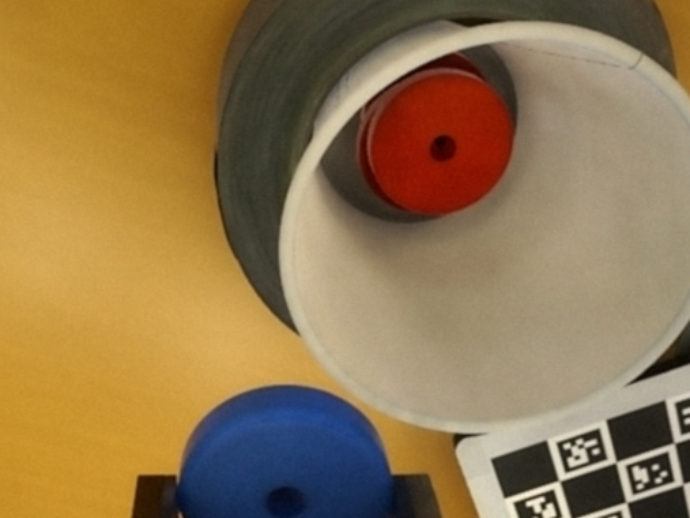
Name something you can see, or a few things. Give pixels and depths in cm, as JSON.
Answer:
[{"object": "blue disc", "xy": [282, 505], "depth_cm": 16.0}, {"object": "red token", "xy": [479, 109], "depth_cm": 24.7}]

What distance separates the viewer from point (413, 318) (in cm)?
24.9

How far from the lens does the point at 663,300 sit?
0.21 m

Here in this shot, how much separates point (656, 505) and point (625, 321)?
0.15m

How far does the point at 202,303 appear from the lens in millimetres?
313

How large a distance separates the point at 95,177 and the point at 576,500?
0.656ft

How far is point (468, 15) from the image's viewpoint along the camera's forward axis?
0.788 ft

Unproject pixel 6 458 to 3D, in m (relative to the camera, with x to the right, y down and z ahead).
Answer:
(-0.125, 0.073, 0.327)

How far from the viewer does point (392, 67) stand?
180mm

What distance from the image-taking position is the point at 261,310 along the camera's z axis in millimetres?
316

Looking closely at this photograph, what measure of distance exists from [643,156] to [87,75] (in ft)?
0.52

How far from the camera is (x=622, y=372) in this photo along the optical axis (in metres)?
0.21

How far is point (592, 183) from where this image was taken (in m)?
0.25

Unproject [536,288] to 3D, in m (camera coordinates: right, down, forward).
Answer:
(0.049, 0.008, 0.250)
